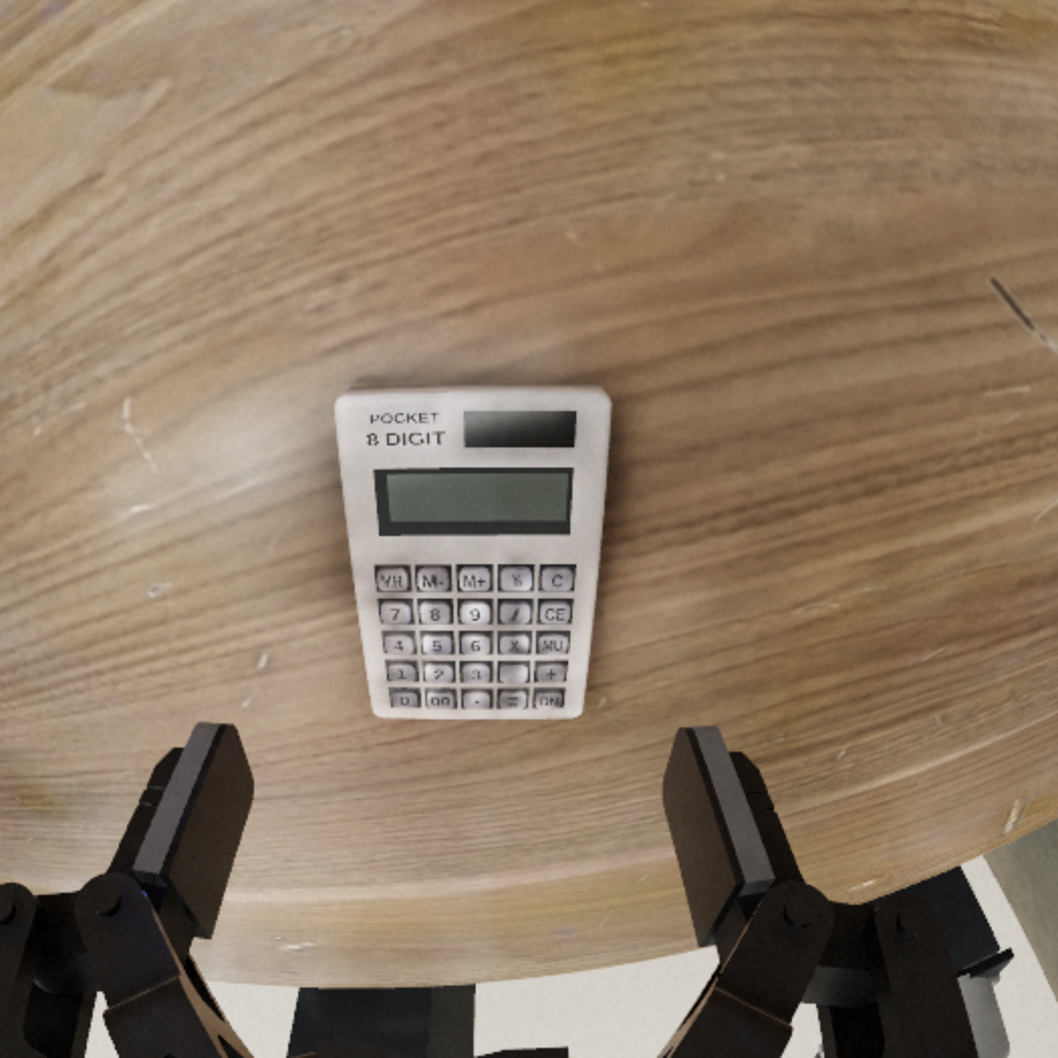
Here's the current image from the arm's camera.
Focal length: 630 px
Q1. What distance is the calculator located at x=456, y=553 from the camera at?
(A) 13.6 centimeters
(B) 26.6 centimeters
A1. (A) 13.6 centimeters

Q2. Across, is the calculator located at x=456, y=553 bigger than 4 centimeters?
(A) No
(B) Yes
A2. (B) Yes

